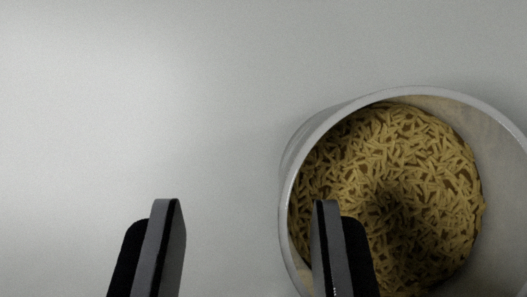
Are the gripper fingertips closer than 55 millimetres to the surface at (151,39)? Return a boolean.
false
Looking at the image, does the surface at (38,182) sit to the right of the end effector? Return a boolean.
false
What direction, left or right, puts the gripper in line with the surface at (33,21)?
left
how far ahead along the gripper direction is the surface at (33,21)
129 millimetres
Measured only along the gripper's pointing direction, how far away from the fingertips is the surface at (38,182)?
73 millimetres
